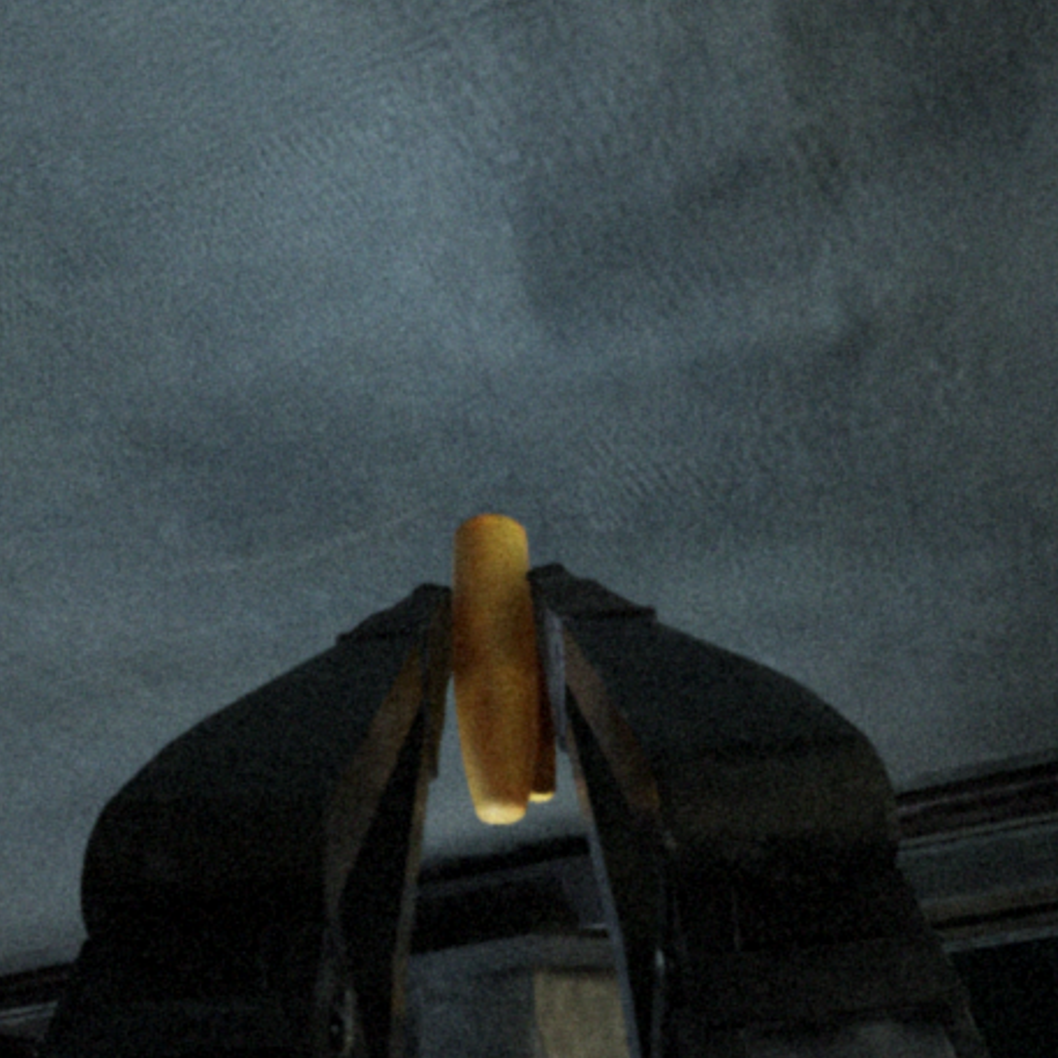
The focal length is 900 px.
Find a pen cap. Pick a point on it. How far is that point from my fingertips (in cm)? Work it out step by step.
Where the fingertips would meet: at (489, 599), depth ≈ 15.2 cm
Pen cap: at (517, 718), depth ≈ 13.1 cm
Forward = object depth − fingertip depth = 13.1 − 15.2 = -2.1 cm
Right of the fingertips ≈ 0.5 cm
Down from the fingertips ≈ 1.6 cm
Distance = √(forward² + right² + down²) = √((-2.1)² + 0.5² + 1.6²) = 2.7 cm
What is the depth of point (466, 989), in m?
0.379
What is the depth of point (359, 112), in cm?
14.5
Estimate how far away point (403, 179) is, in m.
0.154
